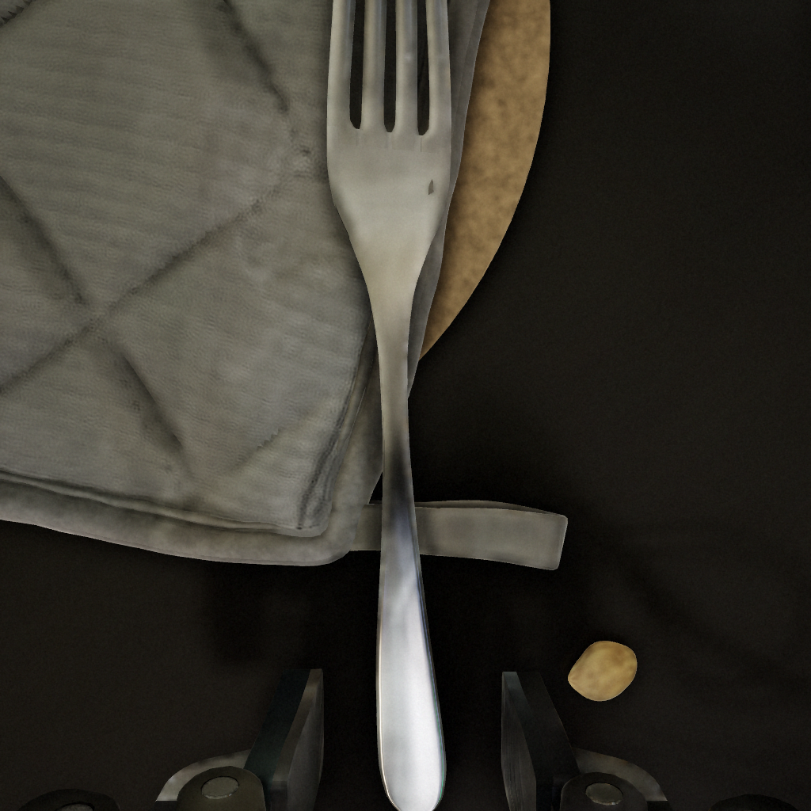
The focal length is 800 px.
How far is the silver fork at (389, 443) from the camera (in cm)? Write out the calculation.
Physical span ~ 13.4 cm
Edge pixels: (389, 132), (389, 799)
Span in pixels = 799 - 132 = 667 px
Distance = focal length * physical span / span in pixels = 800 * 13.4 / 667 = 16.1 cm
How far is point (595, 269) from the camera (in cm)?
16.7
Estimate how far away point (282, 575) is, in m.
0.169
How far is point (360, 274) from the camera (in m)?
0.149
